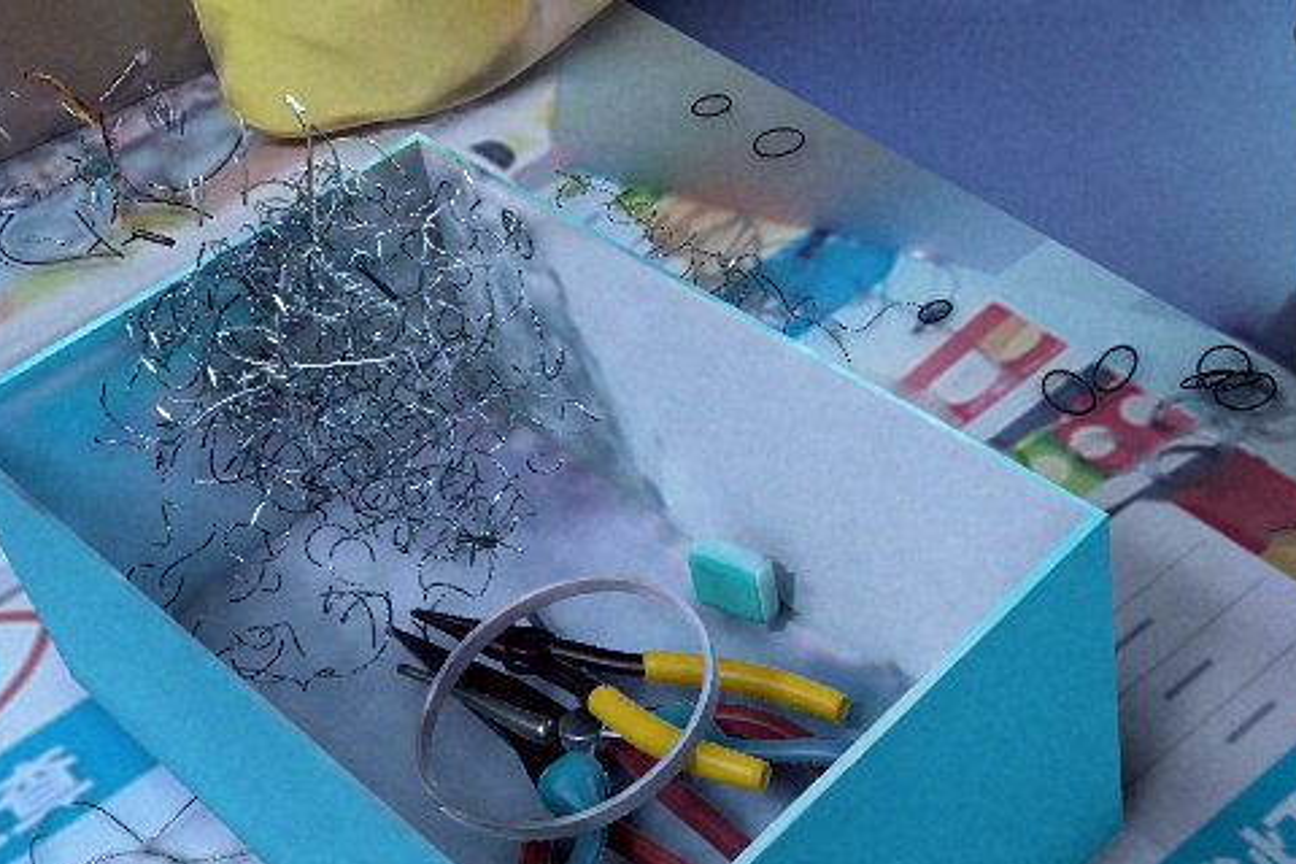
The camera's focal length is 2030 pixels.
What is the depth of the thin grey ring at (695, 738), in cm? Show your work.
Physical size ≈ 8.5 cm
Edges: (456, 820), (680, 596)
Size in the image = √((680 - 456)² + (820 - 596)²) = 317 px
Distance = focal length × physical size / size in the image = 2030 × 8.5 / 317 = 54.4 cm
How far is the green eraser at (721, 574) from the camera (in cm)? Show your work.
Physical size ≈ 2.7 cm
Edges: (688, 564), (777, 593)
Size in the image = √((777 - 688)² + (593 - 564)²) = 94 px
Distance = focal length × physical size / size in the image = 2030 × 2.7 / 94 = 58.3 cm
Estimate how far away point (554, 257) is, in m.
0.578
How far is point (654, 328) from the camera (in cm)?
56.1
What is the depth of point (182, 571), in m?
0.617
